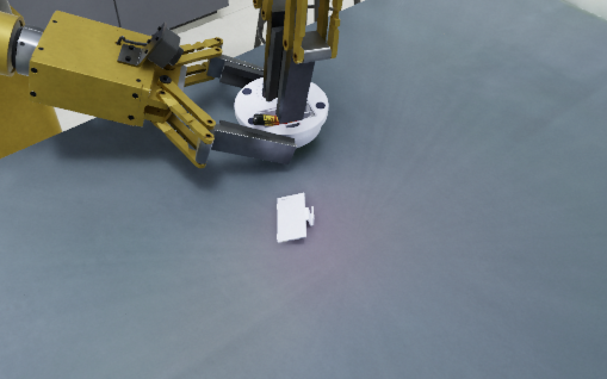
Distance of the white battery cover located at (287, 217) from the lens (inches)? 18.9
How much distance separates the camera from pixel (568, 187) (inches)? 20.3
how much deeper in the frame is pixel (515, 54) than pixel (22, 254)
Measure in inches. 8.8
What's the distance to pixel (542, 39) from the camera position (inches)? 27.5
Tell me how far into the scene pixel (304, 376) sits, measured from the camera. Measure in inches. 15.0
